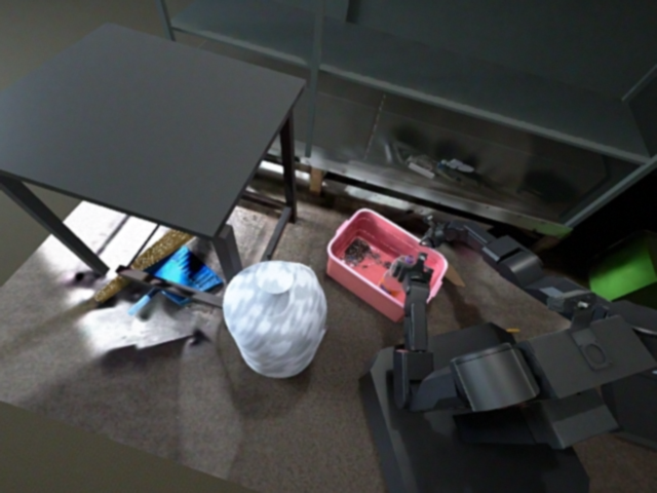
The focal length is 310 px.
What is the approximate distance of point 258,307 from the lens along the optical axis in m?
0.825

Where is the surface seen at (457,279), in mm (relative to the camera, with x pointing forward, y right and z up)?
(1624, 668, -173)

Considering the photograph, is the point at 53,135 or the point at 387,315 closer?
the point at 53,135

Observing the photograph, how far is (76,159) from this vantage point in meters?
0.786

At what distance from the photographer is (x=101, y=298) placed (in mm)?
1323

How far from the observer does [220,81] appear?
1020 millimetres

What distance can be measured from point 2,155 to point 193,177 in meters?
0.453

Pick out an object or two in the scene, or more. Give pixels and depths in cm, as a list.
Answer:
- dark grey table (146,141): 84.7 cm
- white sack (256,317): 82.3 cm

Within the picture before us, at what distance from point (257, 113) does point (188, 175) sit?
1.011 feet

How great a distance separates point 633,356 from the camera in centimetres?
64.6

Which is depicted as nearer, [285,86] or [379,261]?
[285,86]

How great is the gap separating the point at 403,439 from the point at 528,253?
0.737 metres

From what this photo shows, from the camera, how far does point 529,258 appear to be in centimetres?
103.1

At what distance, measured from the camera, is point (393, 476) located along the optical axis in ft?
3.381

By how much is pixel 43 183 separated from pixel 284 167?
0.784 meters

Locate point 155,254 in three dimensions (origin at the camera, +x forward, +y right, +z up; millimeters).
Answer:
(1454, -803, -36)

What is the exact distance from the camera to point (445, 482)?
96.1 centimetres

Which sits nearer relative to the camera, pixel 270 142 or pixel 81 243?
pixel 270 142
